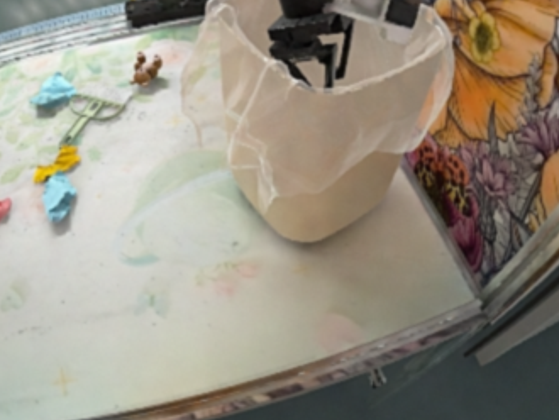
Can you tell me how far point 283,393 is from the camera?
1.602ft

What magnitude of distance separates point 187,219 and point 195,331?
158 mm

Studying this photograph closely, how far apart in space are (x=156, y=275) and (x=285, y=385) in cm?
20.8

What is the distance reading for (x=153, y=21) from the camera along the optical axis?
2.835 ft

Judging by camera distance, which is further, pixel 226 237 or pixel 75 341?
pixel 226 237

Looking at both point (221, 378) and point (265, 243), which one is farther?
point (265, 243)

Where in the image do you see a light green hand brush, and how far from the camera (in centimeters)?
[85, 114], 69.3 centimeters

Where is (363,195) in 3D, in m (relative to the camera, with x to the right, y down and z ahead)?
(0.101, -0.017, 0.539)

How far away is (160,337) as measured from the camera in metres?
0.506

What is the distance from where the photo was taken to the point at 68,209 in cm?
58.9

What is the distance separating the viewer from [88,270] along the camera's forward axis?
54.8 centimetres

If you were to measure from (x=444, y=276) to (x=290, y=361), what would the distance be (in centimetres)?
23.2

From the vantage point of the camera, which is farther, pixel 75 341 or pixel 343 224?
pixel 343 224

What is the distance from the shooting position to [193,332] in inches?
20.20

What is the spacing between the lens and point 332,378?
50.0 centimetres

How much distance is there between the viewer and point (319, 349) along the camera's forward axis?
0.509 meters

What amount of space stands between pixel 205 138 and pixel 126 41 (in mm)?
327

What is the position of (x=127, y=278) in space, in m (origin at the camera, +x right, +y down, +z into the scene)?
(-0.191, 0.089, 0.546)
